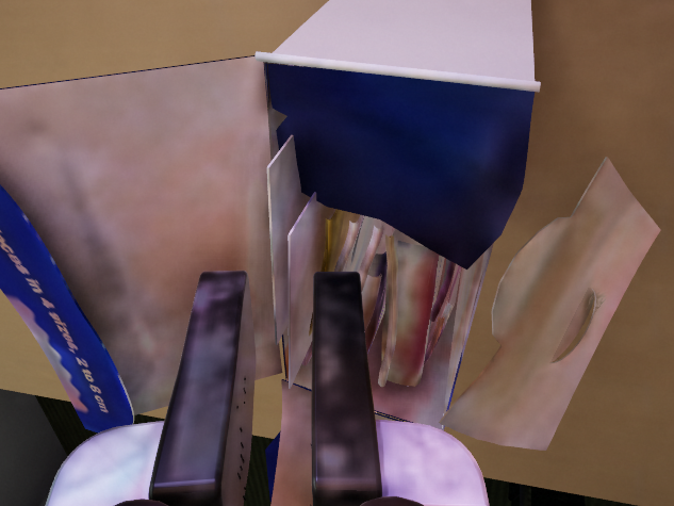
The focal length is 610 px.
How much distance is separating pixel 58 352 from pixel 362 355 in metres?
0.05

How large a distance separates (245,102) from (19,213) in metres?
0.03

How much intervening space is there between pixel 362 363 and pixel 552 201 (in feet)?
0.46

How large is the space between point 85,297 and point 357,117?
50mm

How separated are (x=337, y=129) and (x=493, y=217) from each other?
26 millimetres

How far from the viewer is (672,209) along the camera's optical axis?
0.19 meters

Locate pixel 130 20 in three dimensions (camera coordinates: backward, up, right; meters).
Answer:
(-0.196, 0.076, -0.068)

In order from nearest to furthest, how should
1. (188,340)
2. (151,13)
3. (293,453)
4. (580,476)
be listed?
(188,340) < (293,453) < (151,13) < (580,476)

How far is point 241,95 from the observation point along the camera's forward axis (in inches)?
3.30

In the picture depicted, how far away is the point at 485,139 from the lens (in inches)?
3.18

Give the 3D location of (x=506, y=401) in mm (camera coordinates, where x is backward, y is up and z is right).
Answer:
(-122, -30, 34)

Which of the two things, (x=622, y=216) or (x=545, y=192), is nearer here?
(x=622, y=216)

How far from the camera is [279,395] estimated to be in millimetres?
293

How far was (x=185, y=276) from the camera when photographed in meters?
0.10

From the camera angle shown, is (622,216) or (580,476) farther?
(580,476)

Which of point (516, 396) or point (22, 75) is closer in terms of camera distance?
point (516, 396)

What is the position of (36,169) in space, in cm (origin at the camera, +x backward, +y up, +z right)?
(-7.9, 1.1, -4.0)

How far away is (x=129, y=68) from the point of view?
207 mm

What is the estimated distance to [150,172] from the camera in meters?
0.09

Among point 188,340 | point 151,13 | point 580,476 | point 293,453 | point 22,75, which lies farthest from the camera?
point 580,476

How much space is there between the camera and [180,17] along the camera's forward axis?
0.627ft

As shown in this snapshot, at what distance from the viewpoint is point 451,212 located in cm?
9.0

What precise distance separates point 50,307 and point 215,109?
3.7 centimetres
